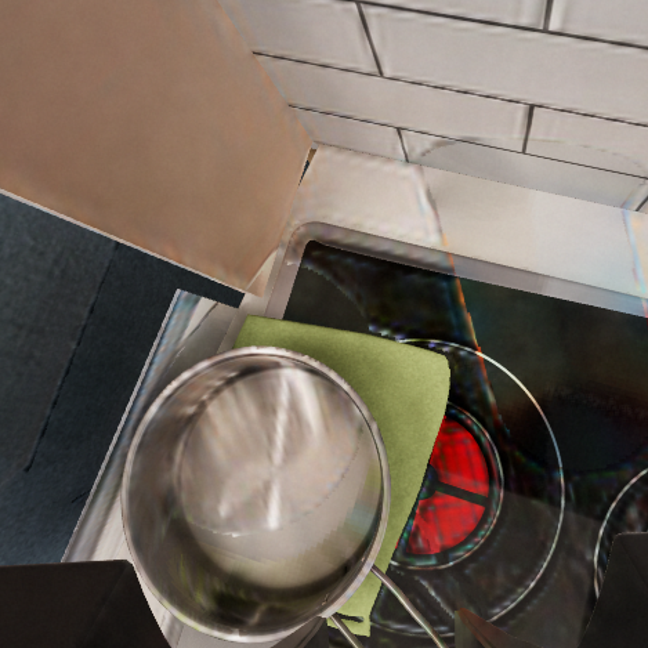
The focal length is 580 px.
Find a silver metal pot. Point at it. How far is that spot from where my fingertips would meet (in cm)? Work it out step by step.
Where the fingertips would meet: at (391, 628), depth ≈ 14.2 cm
Silver metal pot: at (224, 546), depth ≈ 22.9 cm
Ahead = object depth − fingertip depth = 22.9 − 14.2 = 8.7 cm
Right of the fingertips ≈ -6.7 cm
Down from the fingertips ≈ 2.2 cm
Straight-line distance = √(ahead² + right² + down²) = √(8.7² + (-6.7)² + 2.2²) = 11.2 cm
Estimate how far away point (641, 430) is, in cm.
21.9
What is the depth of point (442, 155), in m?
0.24
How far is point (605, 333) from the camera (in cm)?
22.8
